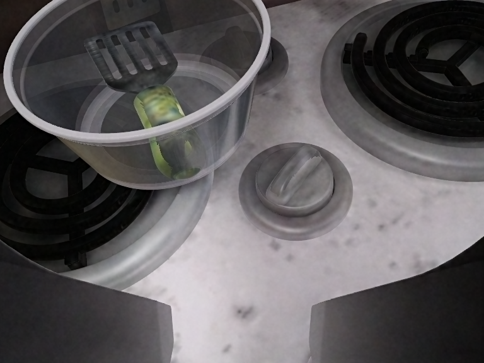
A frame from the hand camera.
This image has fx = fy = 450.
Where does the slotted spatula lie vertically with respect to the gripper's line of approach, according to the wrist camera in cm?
2.8 up
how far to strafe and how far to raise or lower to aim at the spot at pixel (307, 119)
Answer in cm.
3.5 right and 0.8 up
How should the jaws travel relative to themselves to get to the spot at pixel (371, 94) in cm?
6.5 right, 2.4 up and 13.7 forward
